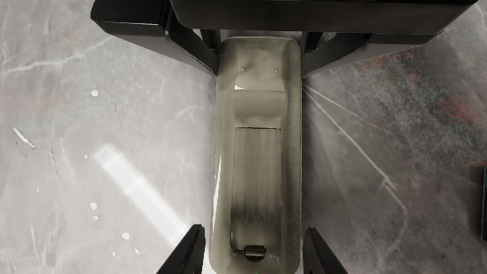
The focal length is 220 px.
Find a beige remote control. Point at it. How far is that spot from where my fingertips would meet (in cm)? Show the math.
Where the fingertips would meet: pixel (253, 237), depth ≈ 9.4 cm
Beige remote control: pixel (253, 78), depth ≈ 12.0 cm
Forward = object depth - fingertip depth = 12.0 - 9.4 = 2.6 cm
Right of the fingertips ≈ 0.0 cm
Down from the fingertips ≈ -7.1 cm
Total distance = sqrt(forward^2 + right^2 + down^2) = sqrt(2.6^2 + 0.0^2 + (-7.1)^2) = 7.6 cm
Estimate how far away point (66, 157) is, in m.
0.140
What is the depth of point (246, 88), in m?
0.121
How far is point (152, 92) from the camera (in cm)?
14.4
